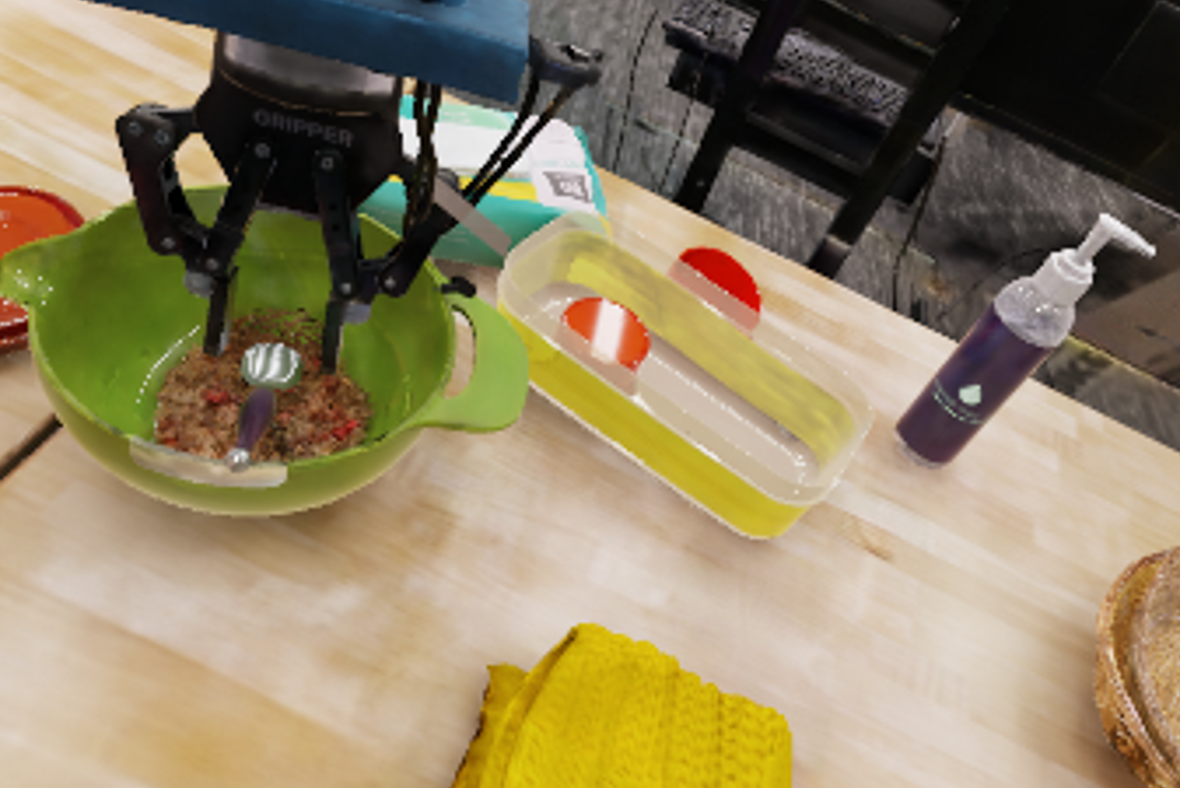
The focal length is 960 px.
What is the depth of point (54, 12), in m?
0.69
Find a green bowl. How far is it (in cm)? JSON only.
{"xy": [106, 376], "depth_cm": 48.0}
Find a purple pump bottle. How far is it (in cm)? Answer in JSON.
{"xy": [999, 341], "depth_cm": 59.1}
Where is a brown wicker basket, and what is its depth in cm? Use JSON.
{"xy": [1132, 747], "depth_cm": 51.2}
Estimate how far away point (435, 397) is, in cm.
45.7
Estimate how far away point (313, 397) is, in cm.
52.5
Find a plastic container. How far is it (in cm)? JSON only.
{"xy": [796, 432], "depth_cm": 63.6}
